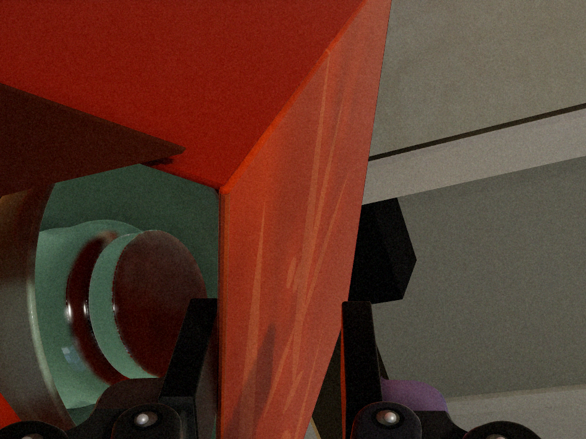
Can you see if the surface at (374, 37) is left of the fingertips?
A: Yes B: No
B
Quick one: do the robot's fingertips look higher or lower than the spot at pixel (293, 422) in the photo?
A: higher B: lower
A
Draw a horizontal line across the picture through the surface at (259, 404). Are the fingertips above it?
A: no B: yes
B
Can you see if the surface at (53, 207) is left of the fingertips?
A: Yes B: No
A
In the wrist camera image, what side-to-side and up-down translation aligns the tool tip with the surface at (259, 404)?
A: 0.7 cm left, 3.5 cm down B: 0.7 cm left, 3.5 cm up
A
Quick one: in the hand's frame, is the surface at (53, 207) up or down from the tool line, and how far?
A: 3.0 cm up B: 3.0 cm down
B
